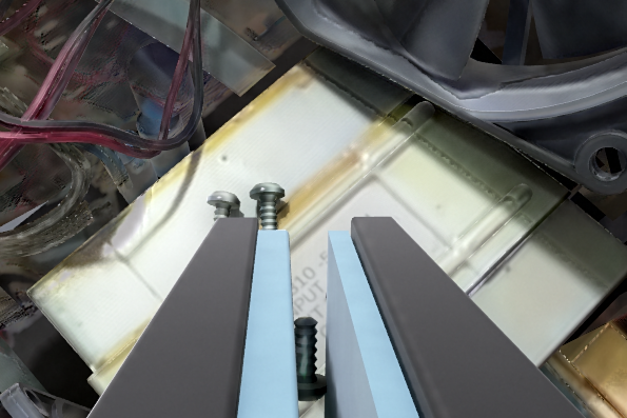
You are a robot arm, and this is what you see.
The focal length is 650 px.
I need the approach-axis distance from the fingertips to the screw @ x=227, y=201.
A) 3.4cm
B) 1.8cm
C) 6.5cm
A)
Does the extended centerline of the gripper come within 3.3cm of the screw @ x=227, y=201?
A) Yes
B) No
A)
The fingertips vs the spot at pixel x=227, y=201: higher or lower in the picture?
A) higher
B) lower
B)
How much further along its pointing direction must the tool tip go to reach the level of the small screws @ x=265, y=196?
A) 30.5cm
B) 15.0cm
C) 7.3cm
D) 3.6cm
D)
